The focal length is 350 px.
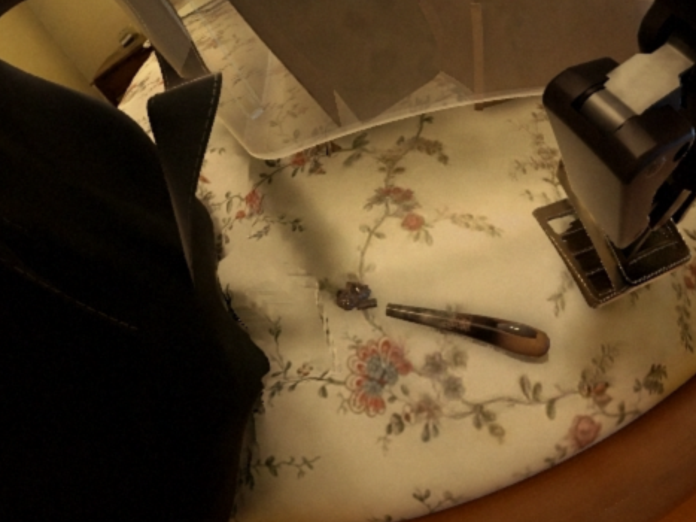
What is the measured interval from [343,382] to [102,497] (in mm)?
130

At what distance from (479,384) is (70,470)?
18.0 cm

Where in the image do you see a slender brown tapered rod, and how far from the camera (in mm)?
[532, 340], 152 mm

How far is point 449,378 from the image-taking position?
16.9cm

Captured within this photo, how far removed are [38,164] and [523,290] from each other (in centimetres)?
24.0

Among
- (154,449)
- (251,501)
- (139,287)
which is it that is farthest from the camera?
(251,501)

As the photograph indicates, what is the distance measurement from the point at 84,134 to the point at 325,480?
232 mm

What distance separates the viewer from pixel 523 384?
158 millimetres

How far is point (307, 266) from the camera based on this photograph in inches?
8.22

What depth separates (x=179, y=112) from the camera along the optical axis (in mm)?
110

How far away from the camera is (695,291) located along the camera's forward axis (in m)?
0.145

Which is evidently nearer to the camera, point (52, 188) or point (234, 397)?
point (52, 188)

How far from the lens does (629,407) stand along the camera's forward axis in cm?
13.9

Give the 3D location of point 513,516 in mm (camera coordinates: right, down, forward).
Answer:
(66, 107, 105)

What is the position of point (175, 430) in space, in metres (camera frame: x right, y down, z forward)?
(-0.070, 0.064, 0.115)

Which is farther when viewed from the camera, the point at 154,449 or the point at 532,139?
the point at 532,139

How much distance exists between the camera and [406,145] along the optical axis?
24.6 cm

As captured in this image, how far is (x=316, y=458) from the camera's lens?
163 millimetres
